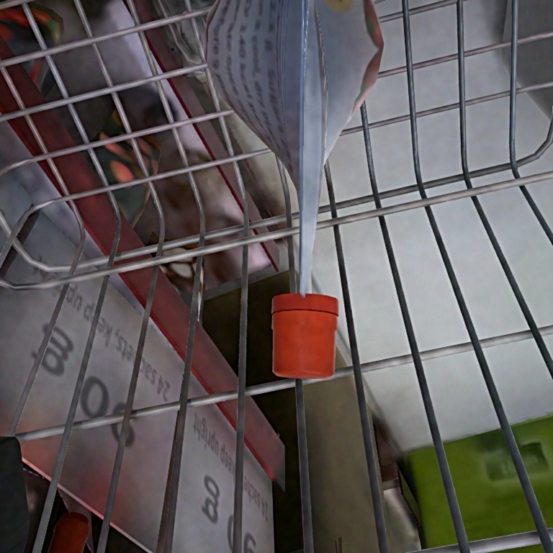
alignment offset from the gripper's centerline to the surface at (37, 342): 0.131 m left, 0.077 m down
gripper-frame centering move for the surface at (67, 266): 0.114 m left, 0.038 m down
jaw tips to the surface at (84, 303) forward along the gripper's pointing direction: 0.292 m
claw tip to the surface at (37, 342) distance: 0.282 m
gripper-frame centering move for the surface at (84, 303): 0.122 m left, 0.073 m down
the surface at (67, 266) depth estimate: 0.328 m
